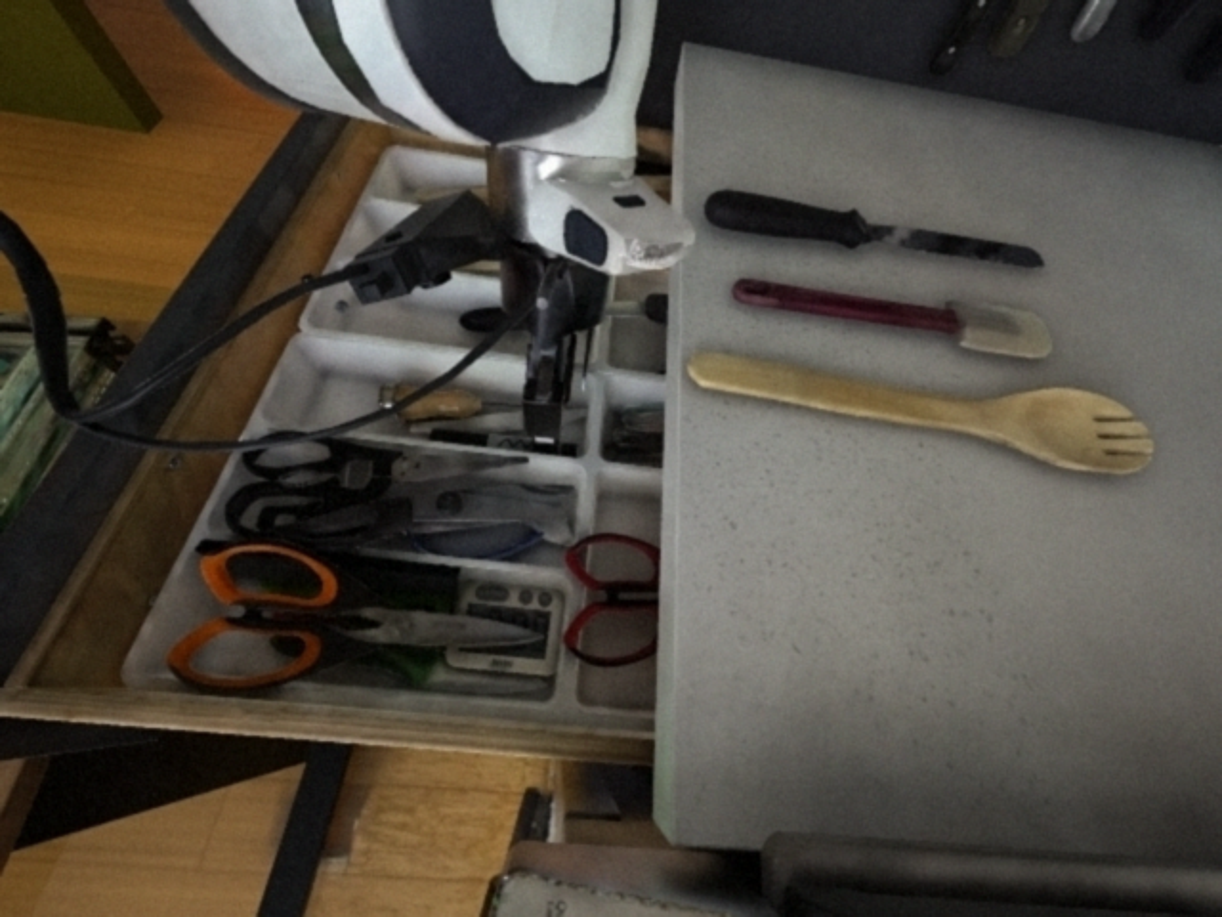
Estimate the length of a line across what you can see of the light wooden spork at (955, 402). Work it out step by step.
True size ≈ 26.0 cm
Endpoints: (750, 357), (1153, 446)
Apparent size = √((1153 - 750)² + (446 - 357)²) = 413 px
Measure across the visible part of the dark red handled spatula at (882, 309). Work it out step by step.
True size ≈ 23.2 cm
Endpoints: (735, 283), (1049, 339)
Apparent size = √((1049 - 735)² + (339 - 283)²) = 319 px
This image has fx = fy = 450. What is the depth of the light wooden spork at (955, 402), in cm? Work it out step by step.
Depth = focal length × true size / apparent size = 450 × 26.0 / 413 = 28.3 cm
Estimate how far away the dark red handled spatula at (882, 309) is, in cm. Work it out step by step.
Depth = focal length × true size / apparent size = 450 × 23.2 / 319 = 32.7 cm
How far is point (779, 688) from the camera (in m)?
0.21
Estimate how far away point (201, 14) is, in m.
0.18
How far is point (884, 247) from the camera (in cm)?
36.8
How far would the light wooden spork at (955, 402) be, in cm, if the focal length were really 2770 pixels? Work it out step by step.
Depth = focal length × true size / apparent size = 2770 × 26.0 / 413 = 174.4 cm
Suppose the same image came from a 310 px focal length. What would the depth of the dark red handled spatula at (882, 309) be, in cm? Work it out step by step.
Depth = focal length × true size / apparent size = 310 × 23.2 / 319 = 22.5 cm
